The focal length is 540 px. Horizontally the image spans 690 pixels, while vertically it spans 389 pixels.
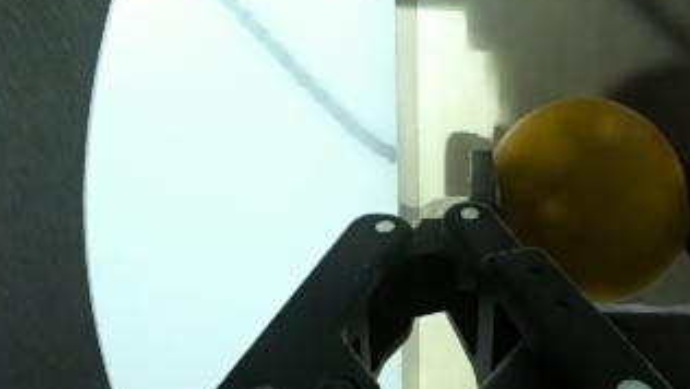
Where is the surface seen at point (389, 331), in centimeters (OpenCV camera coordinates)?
(1.1, 2.9, 12.4)

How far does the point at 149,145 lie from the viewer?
29.9 cm

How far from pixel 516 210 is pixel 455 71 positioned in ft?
0.23

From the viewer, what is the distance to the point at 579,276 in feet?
0.43

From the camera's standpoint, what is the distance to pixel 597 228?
0.12 m

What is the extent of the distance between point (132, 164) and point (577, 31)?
23.3cm

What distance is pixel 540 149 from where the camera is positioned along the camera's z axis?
13.4 cm

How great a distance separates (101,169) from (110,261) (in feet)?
0.18

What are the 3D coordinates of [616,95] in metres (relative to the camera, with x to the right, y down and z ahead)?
(0.098, -0.035, 0.177)

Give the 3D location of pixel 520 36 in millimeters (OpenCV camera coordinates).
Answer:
(62, -55, 176)

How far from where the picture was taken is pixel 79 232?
1.36 meters

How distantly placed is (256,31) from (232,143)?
0.195 ft

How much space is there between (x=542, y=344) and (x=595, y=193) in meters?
0.06

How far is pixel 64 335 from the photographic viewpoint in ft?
5.00

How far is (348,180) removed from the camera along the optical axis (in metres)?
0.28

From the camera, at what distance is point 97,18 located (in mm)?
1103

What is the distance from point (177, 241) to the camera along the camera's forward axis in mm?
324
